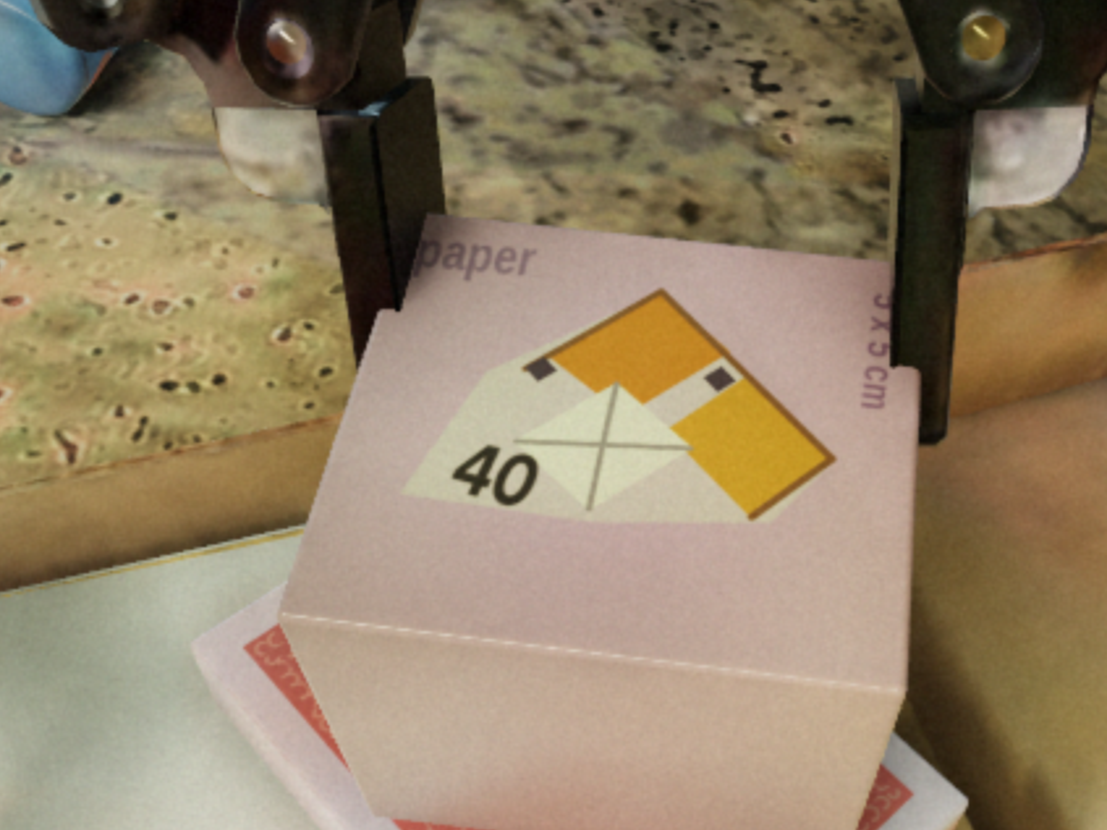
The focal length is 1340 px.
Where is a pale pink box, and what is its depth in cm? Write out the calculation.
Location: (579, 593)
Edge pixels: (314, 499), (913, 574)
Apparent size = √((913 - 314)² + (574 - 499)²) = 604 px
Physical size ≈ 6.1 cm
Distance from the camera = focal length · physical size / apparent size = 1340 · 6.1 / 604 = 13.5 cm
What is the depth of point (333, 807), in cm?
17.7
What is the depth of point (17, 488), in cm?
21.2
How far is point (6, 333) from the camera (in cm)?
28.1
